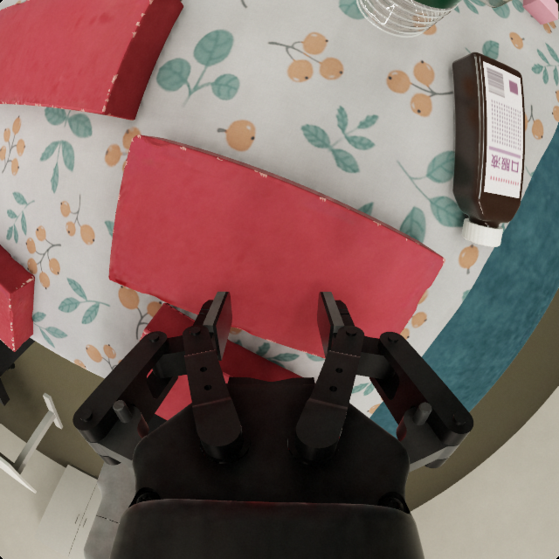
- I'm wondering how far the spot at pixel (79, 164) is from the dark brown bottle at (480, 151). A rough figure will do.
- about 34 centimetres
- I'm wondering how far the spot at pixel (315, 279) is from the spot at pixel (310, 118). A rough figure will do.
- about 12 centimetres
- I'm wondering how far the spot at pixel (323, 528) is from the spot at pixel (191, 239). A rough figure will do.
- about 17 centimetres
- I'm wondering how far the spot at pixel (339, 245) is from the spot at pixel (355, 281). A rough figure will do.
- about 3 centimetres
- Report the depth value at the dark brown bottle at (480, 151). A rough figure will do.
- about 15 centimetres
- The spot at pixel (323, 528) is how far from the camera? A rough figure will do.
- about 3 centimetres
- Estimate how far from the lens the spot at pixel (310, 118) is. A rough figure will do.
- about 18 centimetres
